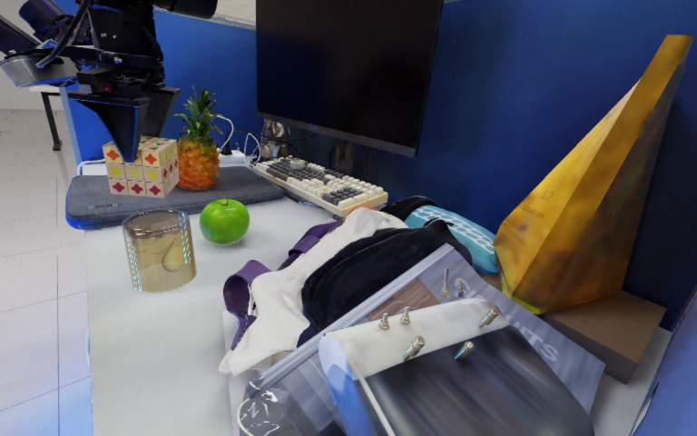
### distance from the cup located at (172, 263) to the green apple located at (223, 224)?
Approx. 114 mm.

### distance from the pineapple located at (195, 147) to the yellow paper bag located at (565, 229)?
Approx. 683 mm.

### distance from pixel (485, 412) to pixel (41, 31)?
Approx. 896 mm.

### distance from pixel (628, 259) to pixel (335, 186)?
Approx. 544 mm.

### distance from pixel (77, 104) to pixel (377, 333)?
Approx. 1078 mm.

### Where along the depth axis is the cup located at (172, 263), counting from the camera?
Approx. 399 mm.

